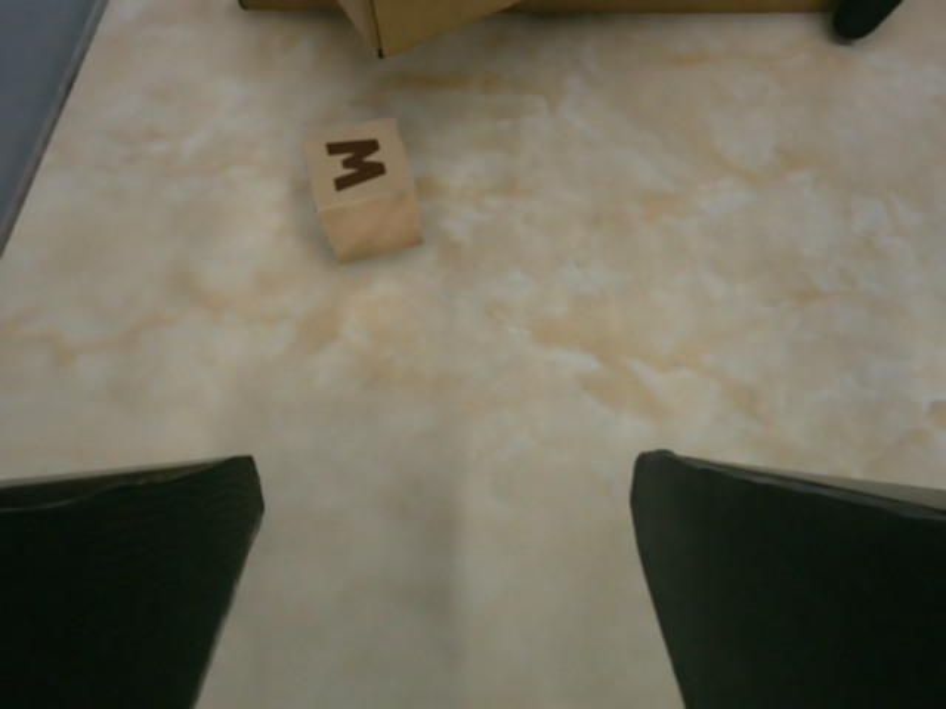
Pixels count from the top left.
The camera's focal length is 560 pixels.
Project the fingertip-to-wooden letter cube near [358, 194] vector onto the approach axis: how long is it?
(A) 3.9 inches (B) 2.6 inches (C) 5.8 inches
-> (A) 3.9 inches
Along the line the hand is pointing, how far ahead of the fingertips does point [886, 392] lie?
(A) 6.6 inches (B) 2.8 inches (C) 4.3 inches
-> (B) 2.8 inches
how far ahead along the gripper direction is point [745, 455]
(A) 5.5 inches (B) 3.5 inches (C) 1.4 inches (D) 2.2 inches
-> (D) 2.2 inches
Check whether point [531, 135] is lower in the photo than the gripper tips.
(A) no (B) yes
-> (A) no
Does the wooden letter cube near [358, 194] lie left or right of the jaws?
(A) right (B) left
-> (B) left
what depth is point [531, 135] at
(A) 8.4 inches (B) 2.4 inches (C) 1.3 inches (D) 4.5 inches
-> (A) 8.4 inches
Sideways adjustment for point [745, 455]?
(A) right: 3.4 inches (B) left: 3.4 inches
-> (A) right: 3.4 inches
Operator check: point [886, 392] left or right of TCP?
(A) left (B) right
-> (B) right
